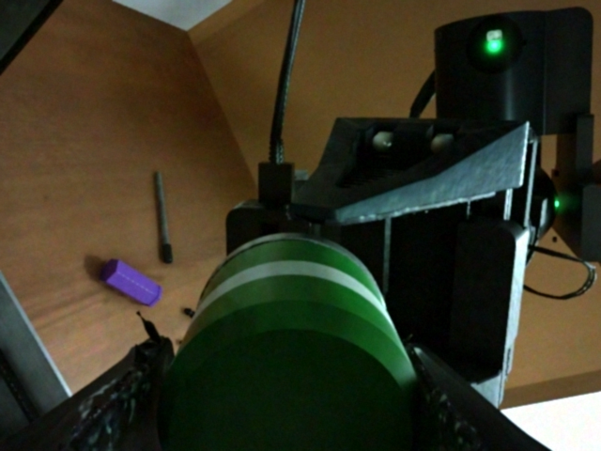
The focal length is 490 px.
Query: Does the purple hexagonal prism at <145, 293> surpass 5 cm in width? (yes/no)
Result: No.
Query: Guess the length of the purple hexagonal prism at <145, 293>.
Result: 6.8 cm.
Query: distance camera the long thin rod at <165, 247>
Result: 60.6 cm.
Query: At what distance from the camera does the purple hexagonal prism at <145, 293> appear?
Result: 52.3 cm.
